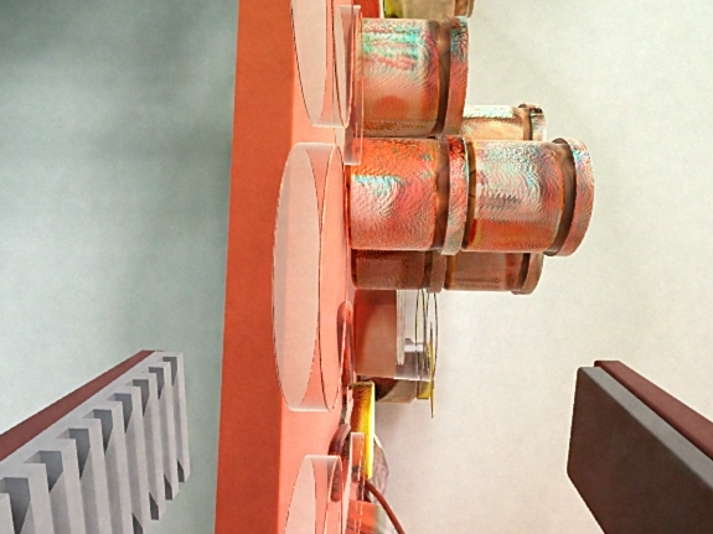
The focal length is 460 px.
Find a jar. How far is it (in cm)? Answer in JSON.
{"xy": [401, 109], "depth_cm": 32.7}
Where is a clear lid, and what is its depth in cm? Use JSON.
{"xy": [313, 279], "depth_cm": 11.3}
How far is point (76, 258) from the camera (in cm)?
69.9
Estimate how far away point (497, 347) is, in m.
0.69
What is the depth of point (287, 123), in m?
0.14
